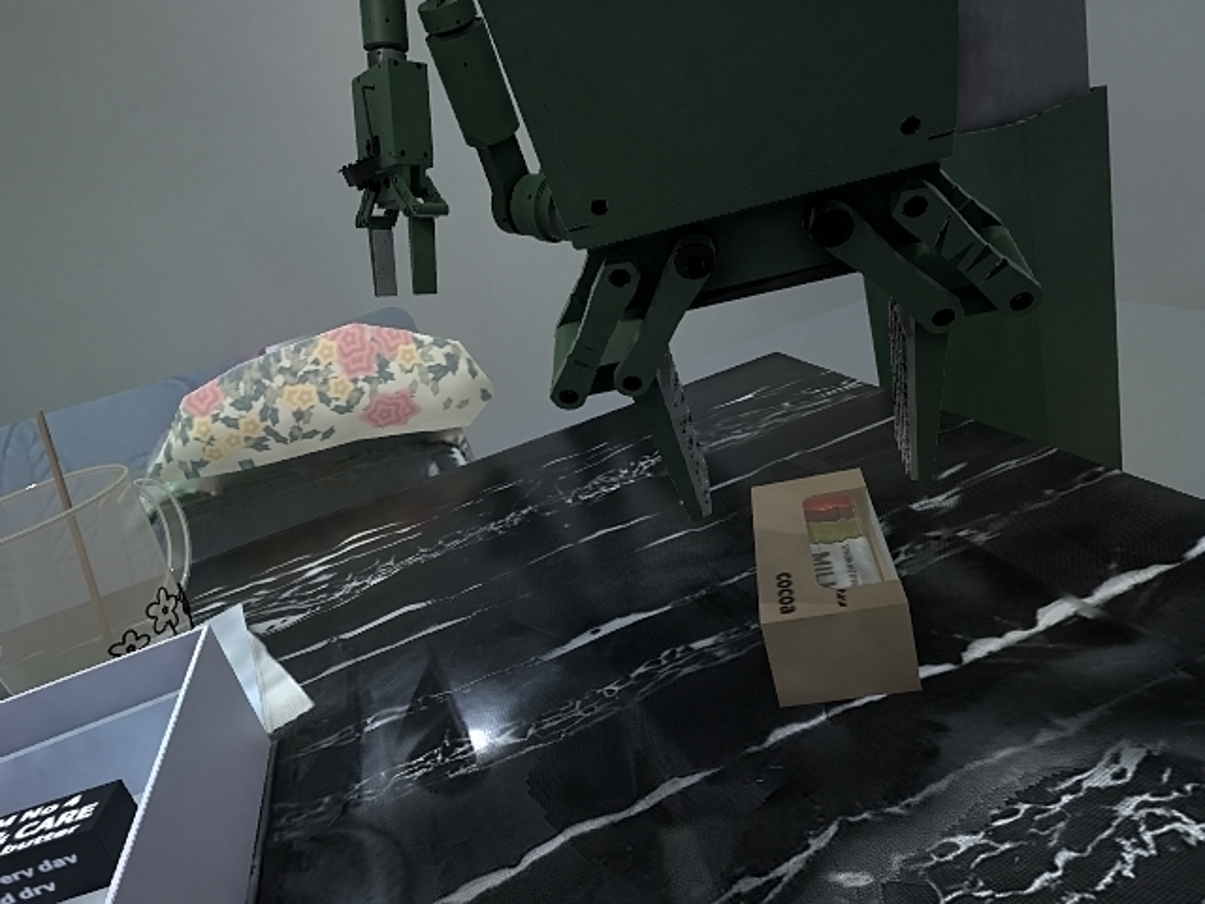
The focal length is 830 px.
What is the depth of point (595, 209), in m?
0.199
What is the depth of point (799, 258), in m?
0.218
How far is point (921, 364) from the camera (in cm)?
24.5
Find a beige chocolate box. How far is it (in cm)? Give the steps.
Pixel: (840, 567)
Edges: (758, 600), (897, 577)
Size in pixels = √((897 - 758)² + (600 - 577)²) = 141 px
Physical size ≈ 4.5 cm
Distance = focal length · physical size / size in pixels = 830 · 4.5 / 141 = 26.5 cm
